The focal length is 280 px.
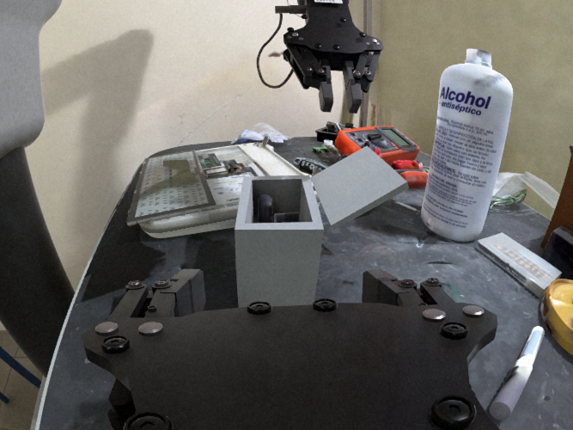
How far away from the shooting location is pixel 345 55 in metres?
0.21

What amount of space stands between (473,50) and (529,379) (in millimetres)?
303

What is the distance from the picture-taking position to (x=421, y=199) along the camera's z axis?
392mm

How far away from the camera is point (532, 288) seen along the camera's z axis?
0.20 meters

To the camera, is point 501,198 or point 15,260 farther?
point 501,198

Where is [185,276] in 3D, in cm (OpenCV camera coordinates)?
(-3.9, 2.3, 10.2)

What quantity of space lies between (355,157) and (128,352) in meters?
0.22

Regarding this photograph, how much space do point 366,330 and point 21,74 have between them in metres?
0.36

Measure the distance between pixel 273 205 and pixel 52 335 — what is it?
0.33 m

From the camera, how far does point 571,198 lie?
22.3 cm

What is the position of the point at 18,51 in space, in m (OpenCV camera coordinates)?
(-0.274, -0.175, 0.161)

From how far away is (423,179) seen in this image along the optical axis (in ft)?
1.37

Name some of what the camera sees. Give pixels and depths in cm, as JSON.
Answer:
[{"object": "grey cardboard box", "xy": [286, 274], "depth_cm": 18.0}, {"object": "flat bit case", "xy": [499, 246], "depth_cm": 25.8}, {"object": "flat patterned panel", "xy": [188, 188], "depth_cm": 32.2}, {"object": "white alcohol bottle", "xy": [474, 172], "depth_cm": 24.6}]

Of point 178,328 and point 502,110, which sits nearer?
point 178,328

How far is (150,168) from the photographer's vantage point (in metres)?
0.40

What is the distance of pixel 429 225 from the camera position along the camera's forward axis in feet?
1.00

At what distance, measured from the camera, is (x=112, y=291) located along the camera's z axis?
0.20 metres

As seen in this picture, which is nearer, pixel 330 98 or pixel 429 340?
pixel 429 340
